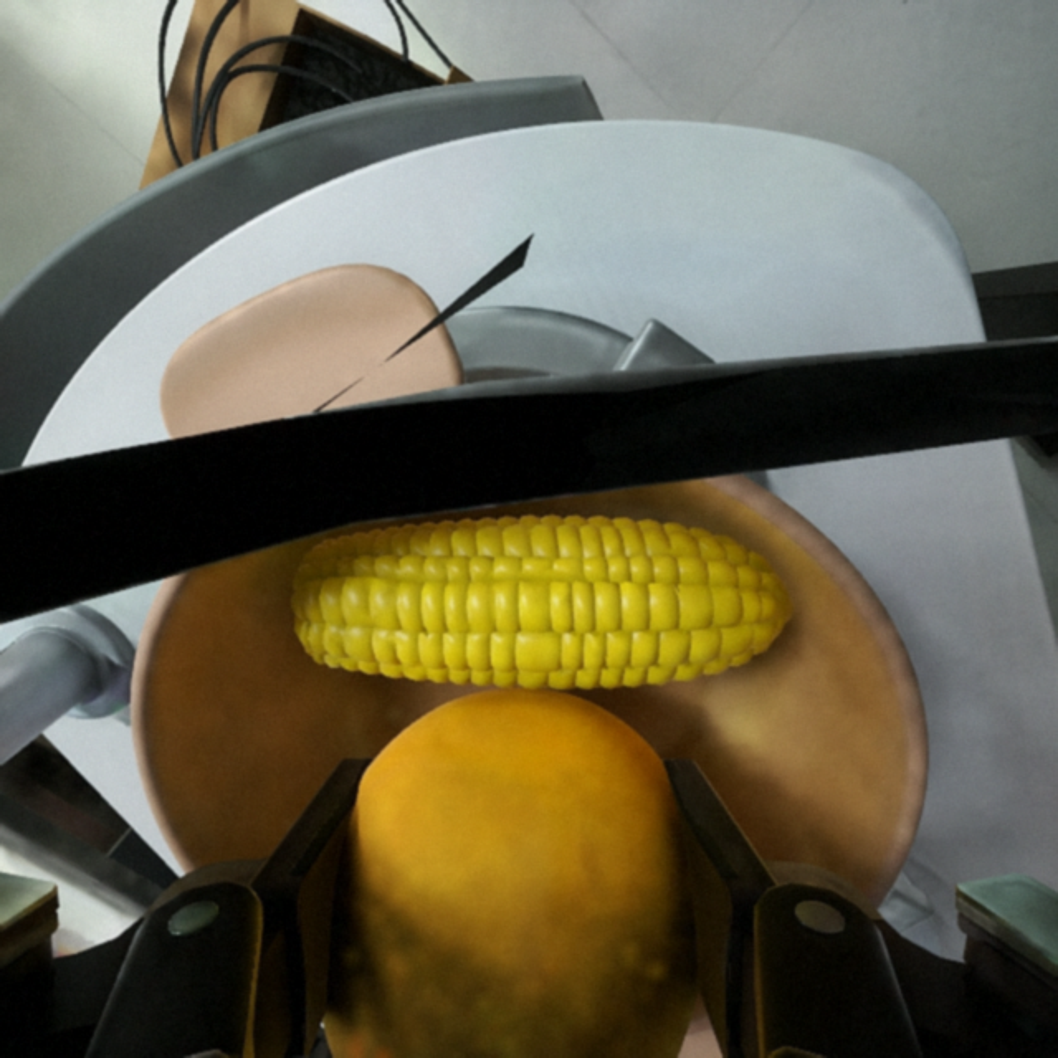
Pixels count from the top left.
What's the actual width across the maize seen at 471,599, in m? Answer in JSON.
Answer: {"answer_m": 0.030}
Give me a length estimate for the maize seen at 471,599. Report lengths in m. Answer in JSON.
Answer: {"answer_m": 0.085}
